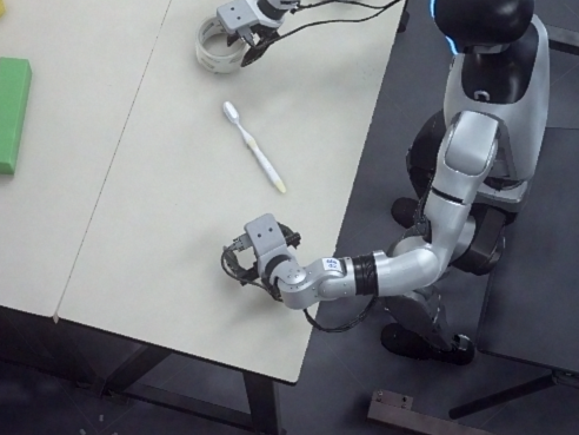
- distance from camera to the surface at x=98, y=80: 240 cm
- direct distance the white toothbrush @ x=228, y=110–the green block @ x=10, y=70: 37 cm
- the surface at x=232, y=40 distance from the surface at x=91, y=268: 45 cm
